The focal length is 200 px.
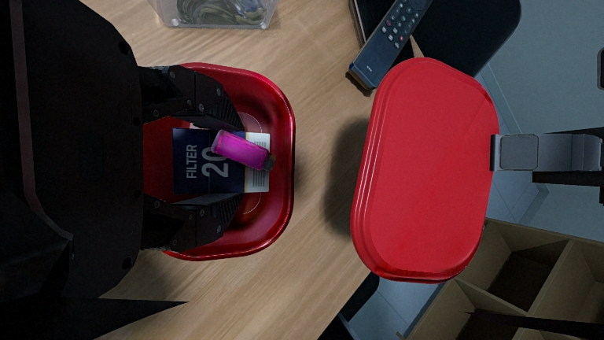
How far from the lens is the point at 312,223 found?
0.850 feet

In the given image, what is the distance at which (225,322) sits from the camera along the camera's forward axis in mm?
229

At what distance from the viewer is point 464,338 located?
4.322 ft

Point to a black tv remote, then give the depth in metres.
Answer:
(374, 70), 0.248 metres

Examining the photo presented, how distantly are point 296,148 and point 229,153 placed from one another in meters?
0.093

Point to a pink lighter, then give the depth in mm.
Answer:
(241,155), 181 mm

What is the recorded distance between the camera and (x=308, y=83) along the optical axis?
0.826 feet

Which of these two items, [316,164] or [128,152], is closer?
[128,152]

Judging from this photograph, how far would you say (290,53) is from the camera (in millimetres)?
243

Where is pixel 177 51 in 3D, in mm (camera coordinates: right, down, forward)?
(-126, -120, 206)

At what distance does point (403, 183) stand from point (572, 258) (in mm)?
1696

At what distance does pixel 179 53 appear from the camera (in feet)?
0.680

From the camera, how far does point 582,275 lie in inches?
43.43

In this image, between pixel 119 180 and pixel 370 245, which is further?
pixel 370 245

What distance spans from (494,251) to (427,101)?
1904 mm

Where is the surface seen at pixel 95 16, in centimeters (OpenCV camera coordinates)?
(-5.7, -4.2, 5.6)

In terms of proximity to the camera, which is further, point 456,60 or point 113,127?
point 456,60

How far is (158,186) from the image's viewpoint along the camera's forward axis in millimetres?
170

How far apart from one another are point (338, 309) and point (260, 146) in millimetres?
242
